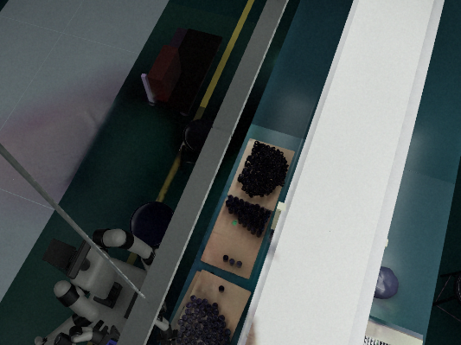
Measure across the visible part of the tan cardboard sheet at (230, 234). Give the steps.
True size ≈ 28.1 cm
Opposite edges: (213, 228), (261, 245)
Apparent size = √((261 - 213)² + (245 - 228)²) = 51 px
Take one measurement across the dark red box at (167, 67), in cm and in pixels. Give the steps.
True size ≈ 41.7 cm
Opposite edges: (153, 96), (177, 48)
Apparent size = √((177 - 153)² + (96 - 48)²) = 54 px
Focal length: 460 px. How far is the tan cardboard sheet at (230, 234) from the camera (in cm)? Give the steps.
Depth = focal length × true size / apparent size = 460 × 28.1 / 51 = 253.5 cm
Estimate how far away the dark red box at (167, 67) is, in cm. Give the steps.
Depth = focal length × true size / apparent size = 460 × 41.7 / 54 = 355.2 cm
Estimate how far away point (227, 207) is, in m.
2.66
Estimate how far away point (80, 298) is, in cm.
210.8
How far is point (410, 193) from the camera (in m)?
2.60
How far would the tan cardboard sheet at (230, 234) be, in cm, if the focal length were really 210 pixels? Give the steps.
Depth = focal length × true size / apparent size = 210 × 28.1 / 51 = 115.7 cm
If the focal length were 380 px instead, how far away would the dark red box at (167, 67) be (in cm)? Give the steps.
Depth = focal length × true size / apparent size = 380 × 41.7 / 54 = 293.4 cm
